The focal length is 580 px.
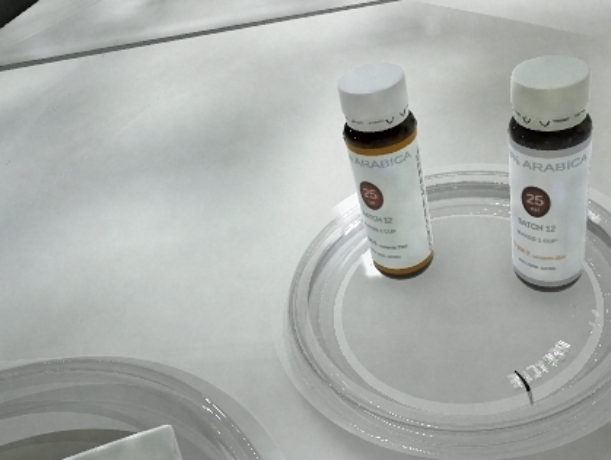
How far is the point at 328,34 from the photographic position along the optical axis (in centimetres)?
43.8

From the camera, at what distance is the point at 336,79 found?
37.3 centimetres

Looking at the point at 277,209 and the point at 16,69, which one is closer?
the point at 277,209

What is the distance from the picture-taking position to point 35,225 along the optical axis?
0.317m

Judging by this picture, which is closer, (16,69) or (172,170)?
(172,170)

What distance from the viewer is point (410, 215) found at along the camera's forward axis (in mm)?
198

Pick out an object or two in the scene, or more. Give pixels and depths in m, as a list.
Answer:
- white bottle [538, 253]: 0.184 m

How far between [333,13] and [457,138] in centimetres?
23.2

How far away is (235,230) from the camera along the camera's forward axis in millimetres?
272

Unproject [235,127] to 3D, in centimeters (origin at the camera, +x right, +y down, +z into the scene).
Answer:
(-4.1, -6.1, 35.2)

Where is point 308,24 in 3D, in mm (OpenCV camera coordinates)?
(3, -166, 465)

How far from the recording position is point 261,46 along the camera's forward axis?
0.449 metres

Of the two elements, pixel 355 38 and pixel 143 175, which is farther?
pixel 355 38

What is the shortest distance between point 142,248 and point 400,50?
0.219 meters

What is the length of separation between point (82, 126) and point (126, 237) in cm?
15.0

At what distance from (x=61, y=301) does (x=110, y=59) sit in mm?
301

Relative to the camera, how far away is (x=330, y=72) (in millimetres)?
384

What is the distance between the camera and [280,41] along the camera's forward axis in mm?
448
